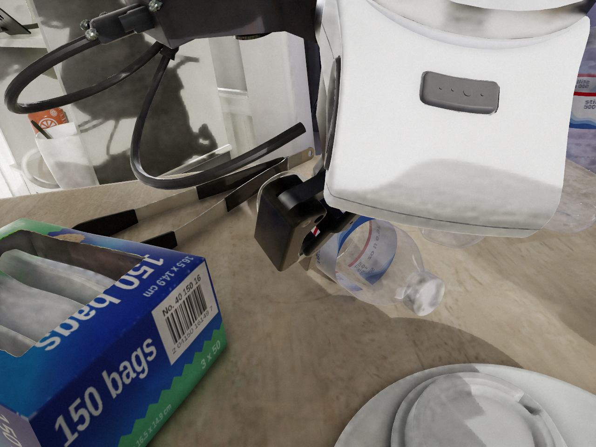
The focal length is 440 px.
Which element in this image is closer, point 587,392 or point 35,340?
point 587,392

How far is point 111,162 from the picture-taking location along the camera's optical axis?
2.400 feet

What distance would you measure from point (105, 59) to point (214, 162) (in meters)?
0.287

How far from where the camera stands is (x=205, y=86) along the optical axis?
84.2 cm

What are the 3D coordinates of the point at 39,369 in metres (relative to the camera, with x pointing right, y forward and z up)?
(-0.122, 0.208, -0.069)

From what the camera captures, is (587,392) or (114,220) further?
(114,220)

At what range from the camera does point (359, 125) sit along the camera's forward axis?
0.388ft

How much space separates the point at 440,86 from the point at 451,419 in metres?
0.172

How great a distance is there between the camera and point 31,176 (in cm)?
73.6

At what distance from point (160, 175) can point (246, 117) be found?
0.229 metres

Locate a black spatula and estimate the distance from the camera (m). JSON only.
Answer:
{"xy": [15, 26], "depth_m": 0.698}

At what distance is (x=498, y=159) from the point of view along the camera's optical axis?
0.117 metres

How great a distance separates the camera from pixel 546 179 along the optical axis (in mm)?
117

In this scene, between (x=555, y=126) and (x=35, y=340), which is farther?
(x=35, y=340)

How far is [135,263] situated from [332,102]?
234mm

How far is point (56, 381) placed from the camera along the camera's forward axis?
20.4cm

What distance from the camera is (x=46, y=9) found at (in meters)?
0.603

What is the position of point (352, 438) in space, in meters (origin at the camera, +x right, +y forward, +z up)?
(0.028, 0.230, -0.112)
